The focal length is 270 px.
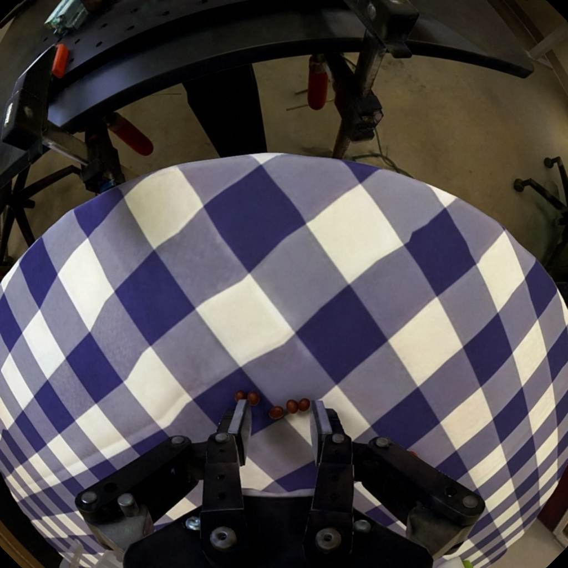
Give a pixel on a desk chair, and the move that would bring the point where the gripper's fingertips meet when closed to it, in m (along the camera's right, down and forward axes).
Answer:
[555,203], offset (1.256, -0.446, 0.583)

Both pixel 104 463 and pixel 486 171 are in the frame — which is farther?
pixel 486 171

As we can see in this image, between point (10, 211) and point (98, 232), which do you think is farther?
point (10, 211)

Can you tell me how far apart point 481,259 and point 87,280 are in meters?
0.271

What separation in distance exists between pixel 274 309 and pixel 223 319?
0.098 feet

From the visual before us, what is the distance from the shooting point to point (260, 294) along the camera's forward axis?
14.9cm

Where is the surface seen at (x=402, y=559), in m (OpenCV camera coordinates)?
(0.031, 0.071, 0.037)

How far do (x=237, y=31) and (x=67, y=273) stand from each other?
0.198 m

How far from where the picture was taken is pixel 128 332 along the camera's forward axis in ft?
0.494

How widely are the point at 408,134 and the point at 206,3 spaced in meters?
1.027

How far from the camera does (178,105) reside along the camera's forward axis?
2.782 ft

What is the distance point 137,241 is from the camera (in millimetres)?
147

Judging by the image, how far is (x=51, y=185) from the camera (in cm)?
86.1

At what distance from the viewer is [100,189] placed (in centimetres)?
16.5

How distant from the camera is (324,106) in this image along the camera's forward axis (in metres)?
0.854

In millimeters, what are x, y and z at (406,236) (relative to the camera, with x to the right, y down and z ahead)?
(74, -29, 147)

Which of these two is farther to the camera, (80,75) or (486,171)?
(486,171)

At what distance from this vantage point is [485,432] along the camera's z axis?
0.156 m
